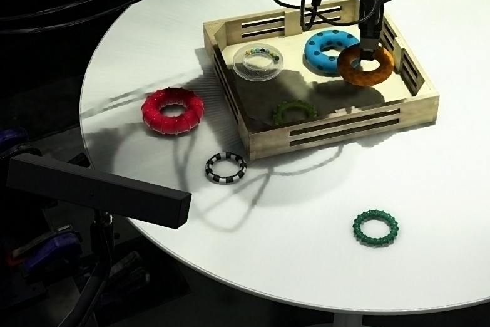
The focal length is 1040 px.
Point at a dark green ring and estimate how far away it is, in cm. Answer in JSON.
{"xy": [393, 233], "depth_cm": 142.9}
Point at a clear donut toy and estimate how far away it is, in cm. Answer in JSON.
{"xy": [268, 72], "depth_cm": 165.7}
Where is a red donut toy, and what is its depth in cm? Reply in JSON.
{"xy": [161, 98], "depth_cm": 160.3}
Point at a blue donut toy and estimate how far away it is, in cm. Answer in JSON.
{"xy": [340, 40], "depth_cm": 171.7}
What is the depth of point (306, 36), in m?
1.76
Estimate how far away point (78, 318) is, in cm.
102.3
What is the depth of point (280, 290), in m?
1.37
